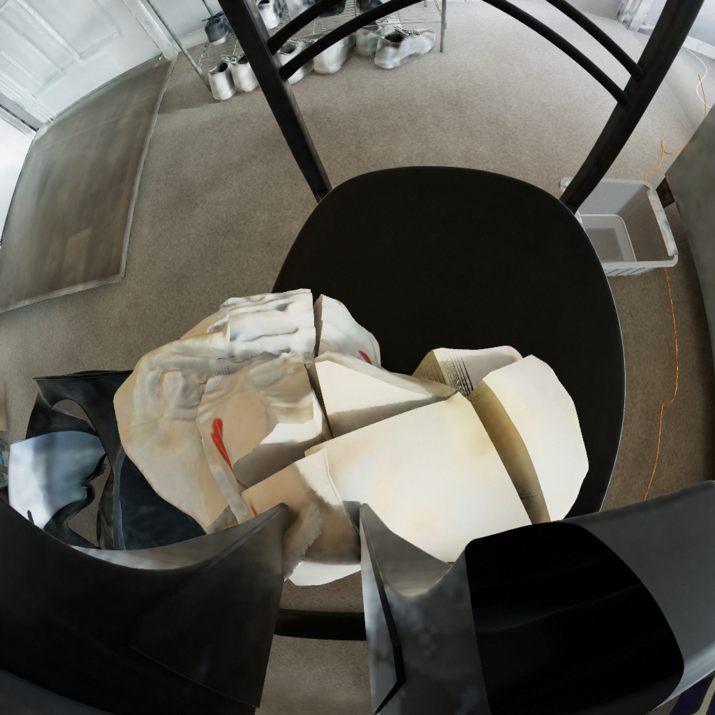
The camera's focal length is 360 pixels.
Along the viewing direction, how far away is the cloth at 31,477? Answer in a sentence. From the viewpoint of this photo, the cloth at 31,477 is 15 in away.
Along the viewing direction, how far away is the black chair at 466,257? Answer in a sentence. From the viewpoint of this photo, the black chair at 466,257 is 15 in away.
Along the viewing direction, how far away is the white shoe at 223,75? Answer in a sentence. From the viewpoint of this photo, the white shoe at 223,75 is 38 in away.
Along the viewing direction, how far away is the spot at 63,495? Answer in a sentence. From the viewpoint of this photo, the spot at 63,495 is 17 in away.
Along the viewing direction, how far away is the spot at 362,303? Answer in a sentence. From the viewpoint of this photo, the spot at 362,303 is 16 in away.
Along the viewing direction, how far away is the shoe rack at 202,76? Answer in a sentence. From the viewpoint of this photo, the shoe rack at 202,76 is 39 in away.
